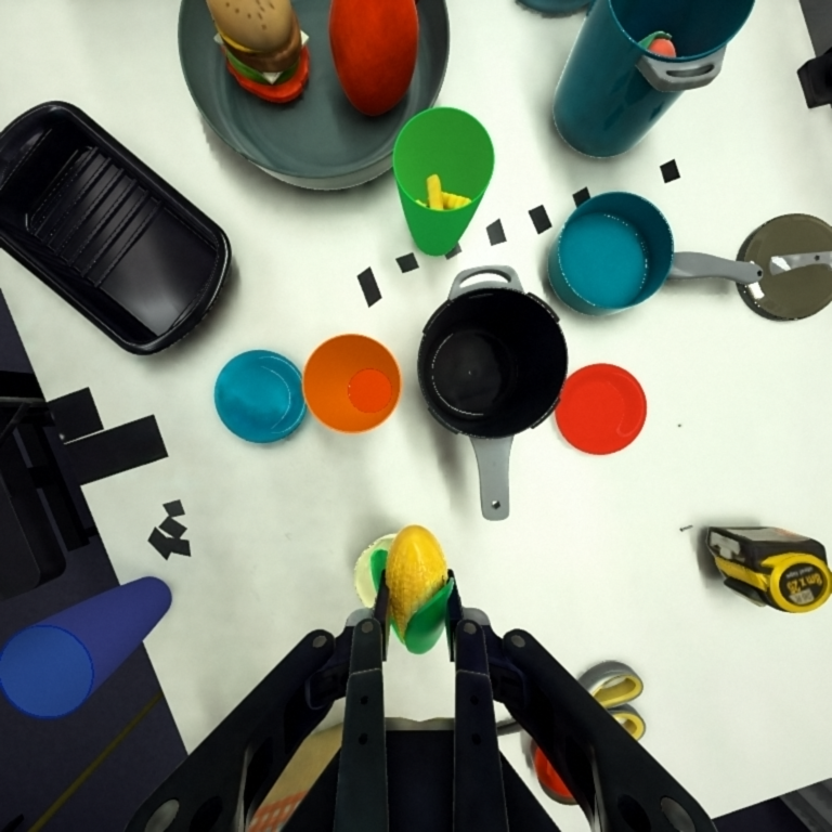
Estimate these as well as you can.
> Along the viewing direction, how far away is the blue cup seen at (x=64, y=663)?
roughly 23.0 cm
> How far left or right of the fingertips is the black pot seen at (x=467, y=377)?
5.4 cm to the right
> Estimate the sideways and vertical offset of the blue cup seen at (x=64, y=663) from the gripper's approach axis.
32.7 cm to the left, then 13.0 cm down
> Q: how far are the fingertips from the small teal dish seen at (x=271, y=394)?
roughly 23.5 cm
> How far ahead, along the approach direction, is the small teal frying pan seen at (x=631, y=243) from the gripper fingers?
roughly 12.5 cm
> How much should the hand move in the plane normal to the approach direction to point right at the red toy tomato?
3.3 cm to the left, then 40.4 cm up
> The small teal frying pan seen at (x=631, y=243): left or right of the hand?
right
